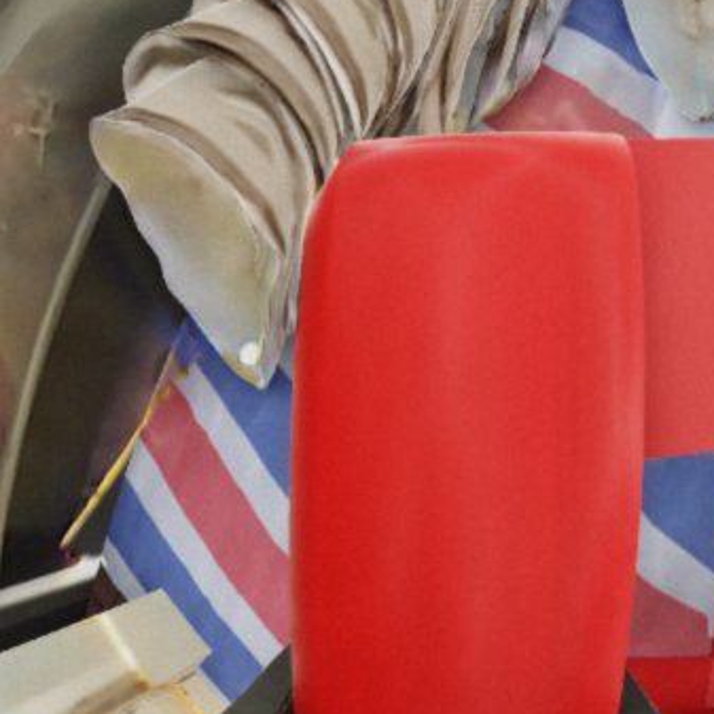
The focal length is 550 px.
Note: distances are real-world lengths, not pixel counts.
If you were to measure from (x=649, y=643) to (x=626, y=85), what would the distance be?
419 millimetres

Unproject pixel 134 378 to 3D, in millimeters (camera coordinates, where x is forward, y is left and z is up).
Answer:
(464, 201, -16)

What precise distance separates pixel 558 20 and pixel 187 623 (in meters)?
0.620

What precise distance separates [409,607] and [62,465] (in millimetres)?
459

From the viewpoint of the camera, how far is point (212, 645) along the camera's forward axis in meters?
0.472

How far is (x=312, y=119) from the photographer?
0.889ft

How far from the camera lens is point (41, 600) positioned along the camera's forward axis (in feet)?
1.522

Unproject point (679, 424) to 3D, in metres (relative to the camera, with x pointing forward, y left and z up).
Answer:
(0.060, -0.040, -0.008)

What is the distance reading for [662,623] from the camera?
12.24 inches

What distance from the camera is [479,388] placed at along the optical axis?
0.206 feet

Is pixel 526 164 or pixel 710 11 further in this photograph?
pixel 710 11

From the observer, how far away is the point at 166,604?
486 millimetres

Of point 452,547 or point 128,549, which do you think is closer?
point 452,547

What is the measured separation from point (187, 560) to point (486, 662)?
0.491 m

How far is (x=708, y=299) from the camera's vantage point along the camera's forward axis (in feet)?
0.198

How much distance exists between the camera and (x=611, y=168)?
0.062 metres

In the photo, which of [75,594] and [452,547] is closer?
[452,547]

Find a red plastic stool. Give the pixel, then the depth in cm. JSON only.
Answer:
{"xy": [458, 452], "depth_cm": 6.2}
